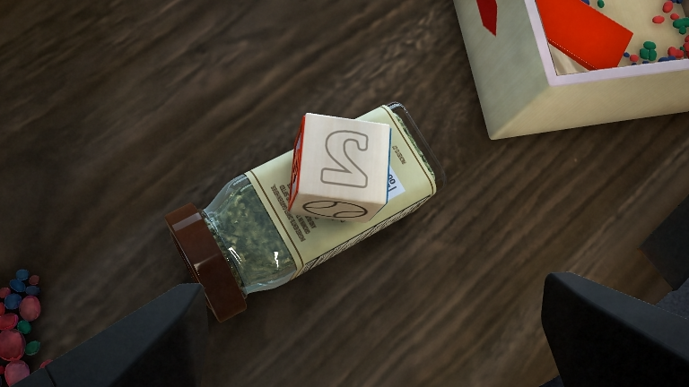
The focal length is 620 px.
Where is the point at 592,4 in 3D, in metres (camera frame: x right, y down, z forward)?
(0.131, -0.100, 0.328)

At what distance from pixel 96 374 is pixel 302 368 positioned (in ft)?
0.648

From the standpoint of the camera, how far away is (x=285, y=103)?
0.292 m

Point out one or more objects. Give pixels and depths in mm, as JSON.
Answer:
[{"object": "block", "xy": [323, 164], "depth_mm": 209}]

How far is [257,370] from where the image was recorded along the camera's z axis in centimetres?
25.8

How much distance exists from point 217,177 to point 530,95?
14.0 cm

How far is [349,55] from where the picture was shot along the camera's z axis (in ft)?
0.996

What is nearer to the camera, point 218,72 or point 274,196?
point 274,196

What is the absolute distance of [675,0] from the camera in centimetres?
33.5

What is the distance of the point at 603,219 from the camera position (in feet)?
0.993

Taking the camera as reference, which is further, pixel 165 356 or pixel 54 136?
pixel 54 136

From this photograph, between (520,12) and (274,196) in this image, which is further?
(520,12)

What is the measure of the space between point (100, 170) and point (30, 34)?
0.072 metres

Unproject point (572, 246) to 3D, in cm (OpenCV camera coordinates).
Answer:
(10.9, 2.5, 29.6)

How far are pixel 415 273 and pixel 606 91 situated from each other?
0.374 feet

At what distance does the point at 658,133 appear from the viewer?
0.321 meters

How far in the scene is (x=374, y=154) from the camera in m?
0.213

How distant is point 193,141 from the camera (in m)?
0.280
